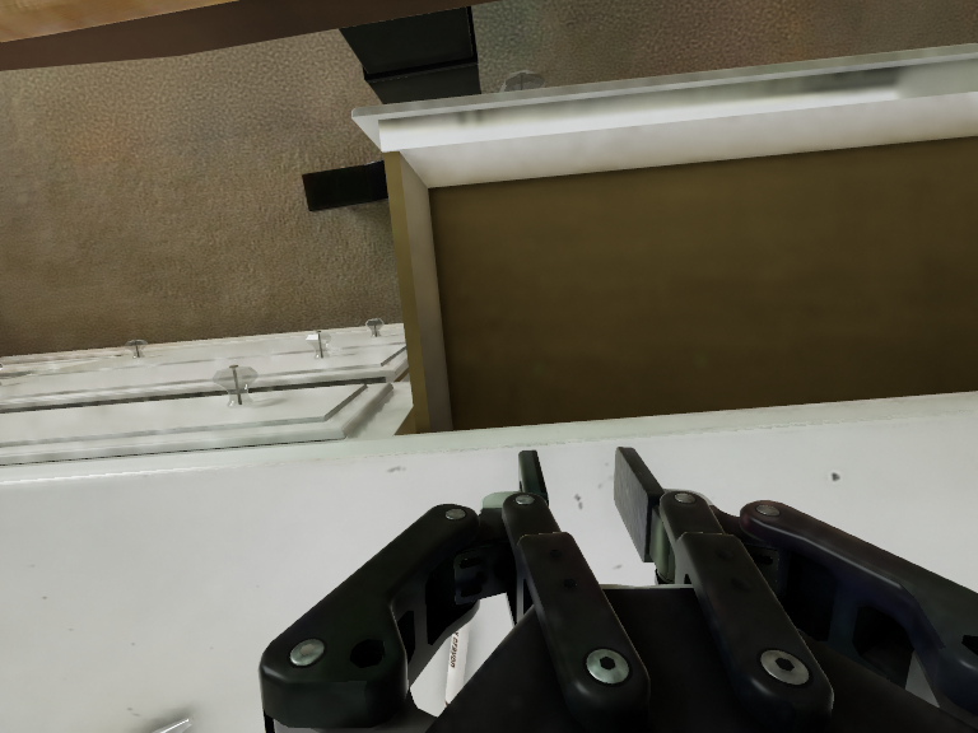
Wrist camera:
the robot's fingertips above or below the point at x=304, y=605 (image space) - above
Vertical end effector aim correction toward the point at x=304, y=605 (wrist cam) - down
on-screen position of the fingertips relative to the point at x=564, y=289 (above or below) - below
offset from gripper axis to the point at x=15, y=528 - 26 centimetres to the left and 5 centimetres down
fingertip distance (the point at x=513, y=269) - 29 centimetres
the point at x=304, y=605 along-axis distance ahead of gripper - 4 centimetres
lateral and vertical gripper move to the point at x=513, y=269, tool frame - 1 centimetre to the left and 7 centimetres up
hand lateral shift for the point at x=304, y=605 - 12 centimetres to the left
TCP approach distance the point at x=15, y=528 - 4 centimetres
